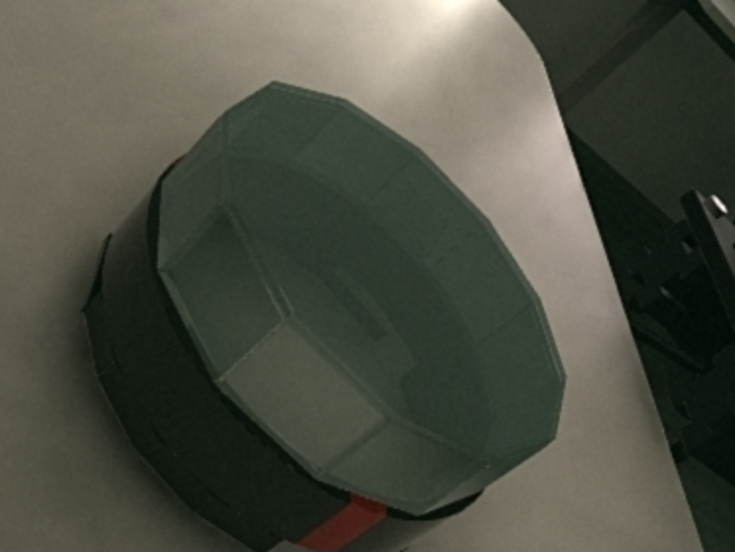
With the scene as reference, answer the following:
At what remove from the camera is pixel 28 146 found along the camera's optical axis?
191mm

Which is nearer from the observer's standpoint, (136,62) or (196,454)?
(196,454)

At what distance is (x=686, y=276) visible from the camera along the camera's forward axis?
34.4 cm

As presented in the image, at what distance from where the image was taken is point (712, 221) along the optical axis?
0.352m

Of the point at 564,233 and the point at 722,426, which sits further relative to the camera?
the point at 564,233

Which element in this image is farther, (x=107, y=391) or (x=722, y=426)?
(x=722, y=426)

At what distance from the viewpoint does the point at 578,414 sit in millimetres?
288

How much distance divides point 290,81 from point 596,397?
0.465ft

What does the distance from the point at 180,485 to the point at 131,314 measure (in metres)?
0.030

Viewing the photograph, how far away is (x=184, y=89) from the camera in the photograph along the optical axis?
9.69 inches

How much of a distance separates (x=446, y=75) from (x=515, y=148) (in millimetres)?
43

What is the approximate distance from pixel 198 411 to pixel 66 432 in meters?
0.022

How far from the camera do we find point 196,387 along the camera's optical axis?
15.0 cm

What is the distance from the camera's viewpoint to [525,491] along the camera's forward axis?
0.239 m

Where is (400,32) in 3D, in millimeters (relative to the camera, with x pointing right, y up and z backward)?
(14, 103, -396)

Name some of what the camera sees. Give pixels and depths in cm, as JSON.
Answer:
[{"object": "short faceted cylinder", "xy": [255, 275], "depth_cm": 14.4}]

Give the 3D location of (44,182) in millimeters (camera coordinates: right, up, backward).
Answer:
(-64, 18, -188)

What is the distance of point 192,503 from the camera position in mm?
159
